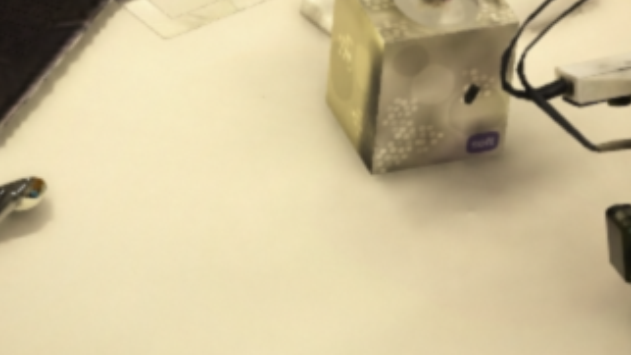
Let me know the depth of pixel x=316, y=244. Roughly is fine.
=> 3.0m
Quick one: depth of the cube tissue box at x=414, y=93? Roughly is fine.
=> 3.0m
Depth of pixel x=373, y=2 from the viewer? Roughly is fine.
=> 3.0m
Pixel x=575, y=81 is how far from the camera? Roughly is fine.
=> 2.8m
How far away from the viewer does pixel x=138, y=183 sit? Roughly is fine.
=> 3.0m
